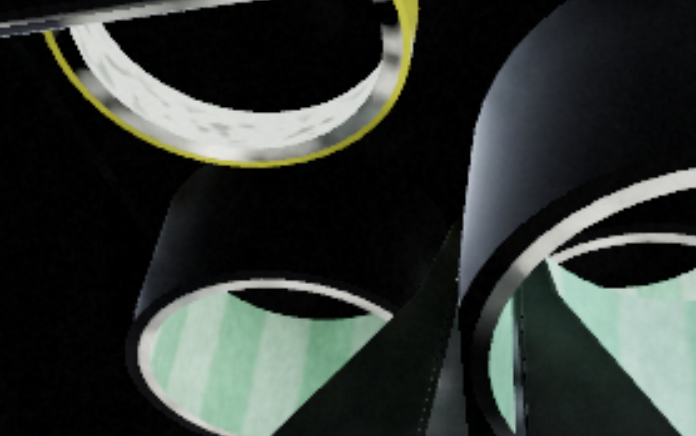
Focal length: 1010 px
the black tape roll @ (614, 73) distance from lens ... 14.0cm
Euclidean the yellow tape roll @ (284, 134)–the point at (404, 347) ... 14.7cm
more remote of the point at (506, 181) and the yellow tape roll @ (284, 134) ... the yellow tape roll @ (284, 134)
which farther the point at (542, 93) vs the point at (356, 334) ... the point at (356, 334)
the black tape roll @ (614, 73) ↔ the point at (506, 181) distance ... 2.2cm
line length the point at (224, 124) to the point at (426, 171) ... 5.8cm
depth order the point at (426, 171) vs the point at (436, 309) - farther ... the point at (426, 171)
